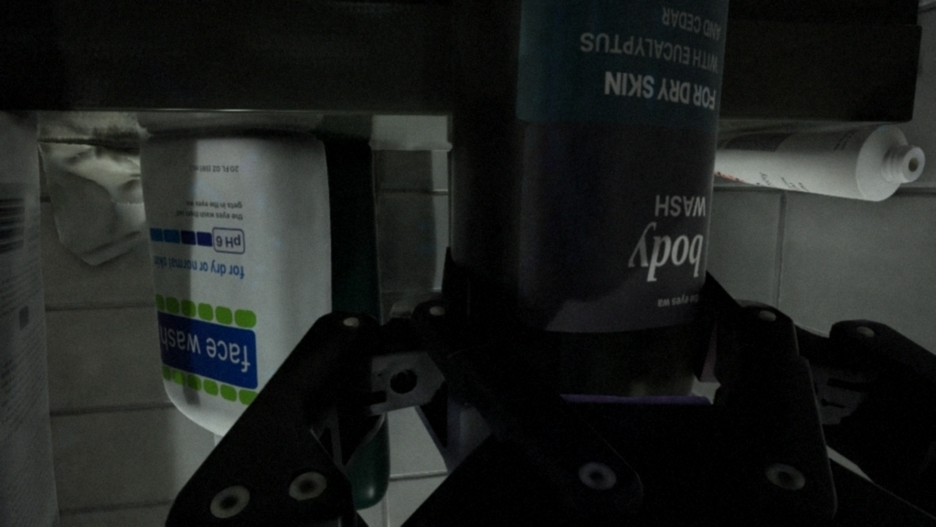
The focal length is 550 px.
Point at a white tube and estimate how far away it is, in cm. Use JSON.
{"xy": [819, 168], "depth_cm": 22.6}
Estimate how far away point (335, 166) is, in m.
0.303
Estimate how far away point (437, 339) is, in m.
0.110
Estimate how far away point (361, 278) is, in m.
0.315
